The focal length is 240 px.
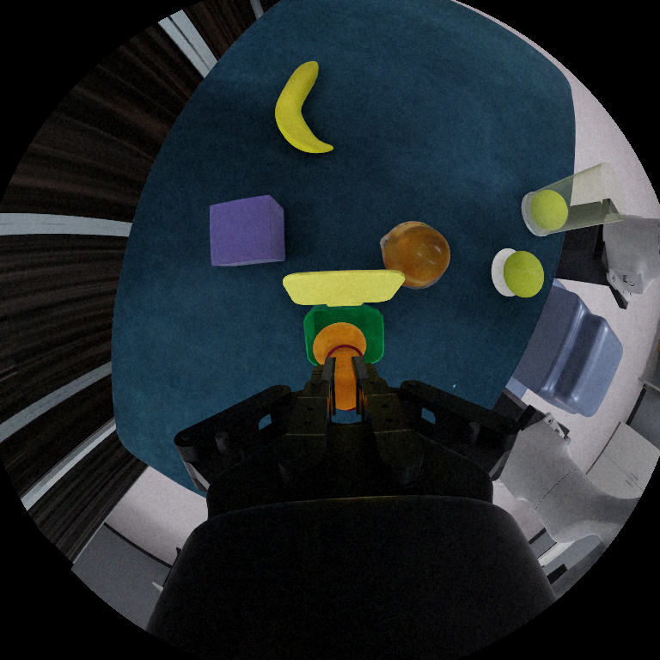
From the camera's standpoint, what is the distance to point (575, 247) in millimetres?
313

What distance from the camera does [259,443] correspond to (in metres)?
0.094

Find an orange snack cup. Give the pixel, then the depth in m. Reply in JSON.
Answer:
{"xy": [431, 254], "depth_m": 0.234}

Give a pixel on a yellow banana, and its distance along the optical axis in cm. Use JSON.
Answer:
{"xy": [290, 114], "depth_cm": 21.8}

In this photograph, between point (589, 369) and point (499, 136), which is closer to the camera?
point (499, 136)

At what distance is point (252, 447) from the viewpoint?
90 millimetres

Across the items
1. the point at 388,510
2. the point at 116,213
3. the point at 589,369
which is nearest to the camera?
the point at 388,510

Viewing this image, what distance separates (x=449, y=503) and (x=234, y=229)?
26.8cm

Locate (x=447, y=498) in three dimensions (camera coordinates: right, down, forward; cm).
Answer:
(1.6, 2.4, 2.5)

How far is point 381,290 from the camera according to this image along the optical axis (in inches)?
7.52

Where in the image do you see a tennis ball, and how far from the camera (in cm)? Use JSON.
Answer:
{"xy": [516, 278], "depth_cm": 24.3}

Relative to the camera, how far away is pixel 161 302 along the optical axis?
0.318 m

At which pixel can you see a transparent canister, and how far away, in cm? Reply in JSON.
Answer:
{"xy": [545, 211], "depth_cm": 21.5}

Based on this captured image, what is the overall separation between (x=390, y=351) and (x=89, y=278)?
36.19 inches

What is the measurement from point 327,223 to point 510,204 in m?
0.282

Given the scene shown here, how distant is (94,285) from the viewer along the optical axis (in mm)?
547

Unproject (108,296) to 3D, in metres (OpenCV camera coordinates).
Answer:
(-0.837, -0.128, 0.645)

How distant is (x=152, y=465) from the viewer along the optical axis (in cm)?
41.6

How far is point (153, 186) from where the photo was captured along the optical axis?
0.891 feet

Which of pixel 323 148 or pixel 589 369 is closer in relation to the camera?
pixel 323 148

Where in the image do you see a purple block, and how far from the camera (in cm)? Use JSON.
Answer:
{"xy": [232, 245], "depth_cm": 23.2}

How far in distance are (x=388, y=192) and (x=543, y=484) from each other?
0.511 m
